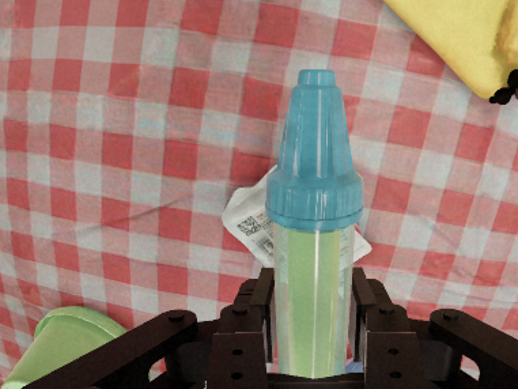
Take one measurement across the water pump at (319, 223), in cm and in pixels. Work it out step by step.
True size ~ 2.5 cm
Edge pixels: (273, 223), (354, 223)
Size in pixels = 354 - 273 = 81 px
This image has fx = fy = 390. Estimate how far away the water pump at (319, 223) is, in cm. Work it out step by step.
Depth = focal length * true size / size in pixels = 390 * 2.5 / 81 = 12.0 cm
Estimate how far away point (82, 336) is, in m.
0.326
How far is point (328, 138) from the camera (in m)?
0.108
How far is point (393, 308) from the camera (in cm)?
11.0
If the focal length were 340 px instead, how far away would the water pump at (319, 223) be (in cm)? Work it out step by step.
Depth = focal length * true size / size in pixels = 340 * 2.5 / 81 = 10.5 cm
